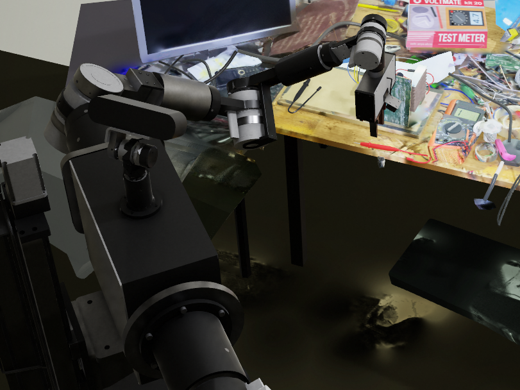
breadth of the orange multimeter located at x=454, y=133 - 0.10 metres
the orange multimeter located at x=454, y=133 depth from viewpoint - 2.86 metres
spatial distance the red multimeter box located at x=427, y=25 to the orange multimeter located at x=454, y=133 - 0.36 metres
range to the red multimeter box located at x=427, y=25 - 3.08 metres
